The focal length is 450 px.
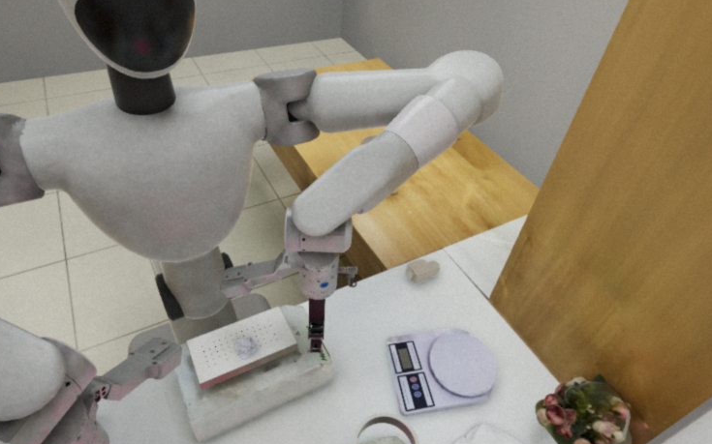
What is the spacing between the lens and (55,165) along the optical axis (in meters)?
0.61

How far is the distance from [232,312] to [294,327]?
45.3cm

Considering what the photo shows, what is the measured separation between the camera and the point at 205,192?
2.258 ft

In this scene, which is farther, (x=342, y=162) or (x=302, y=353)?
(x=302, y=353)

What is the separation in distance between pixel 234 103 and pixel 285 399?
552 mm

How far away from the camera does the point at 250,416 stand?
0.83 meters

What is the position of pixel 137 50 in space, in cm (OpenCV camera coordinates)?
(-24.4, -19.1, 50.1)

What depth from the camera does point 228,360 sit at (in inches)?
30.06

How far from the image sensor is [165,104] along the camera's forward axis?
63.7 centimetres

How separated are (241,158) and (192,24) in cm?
22.1

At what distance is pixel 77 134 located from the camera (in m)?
0.61

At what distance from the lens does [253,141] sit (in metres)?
0.74

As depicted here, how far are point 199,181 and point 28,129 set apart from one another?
8.73 inches

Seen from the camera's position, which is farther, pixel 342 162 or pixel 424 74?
pixel 424 74

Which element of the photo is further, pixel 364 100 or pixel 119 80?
pixel 364 100

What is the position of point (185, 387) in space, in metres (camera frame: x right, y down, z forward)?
(-0.294, 0.286, 0.776)

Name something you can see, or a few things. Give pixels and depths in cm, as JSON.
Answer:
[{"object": "hot plate", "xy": [278, 358], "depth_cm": 82.8}, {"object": "flowers", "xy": [604, 429], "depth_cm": 73.3}, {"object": "lilac kitchen scale", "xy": [433, 383], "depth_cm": 90.1}]

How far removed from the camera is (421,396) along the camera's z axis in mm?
881
